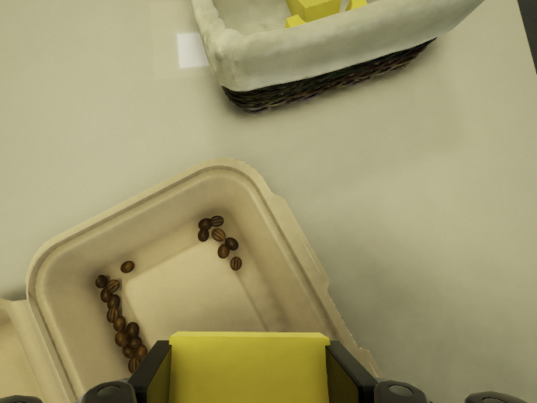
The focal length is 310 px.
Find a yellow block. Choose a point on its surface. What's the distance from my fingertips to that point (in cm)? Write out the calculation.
Where the fingertips would meet: at (248, 362), depth ≈ 12.2 cm
Yellow block: at (254, 363), depth ≈ 11.1 cm
Ahead = object depth - fingertip depth = 11.1 - 12.2 = -1.1 cm
Right of the fingertips ≈ 0.2 cm
Down from the fingertips ≈ -0.6 cm
Distance = sqrt(ahead^2 + right^2 + down^2) = sqrt((-1.1)^2 + 0.2^2 + (-0.6)^2) = 1.3 cm
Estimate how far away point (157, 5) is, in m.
0.26
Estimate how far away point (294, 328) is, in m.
0.21
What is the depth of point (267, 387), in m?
0.11
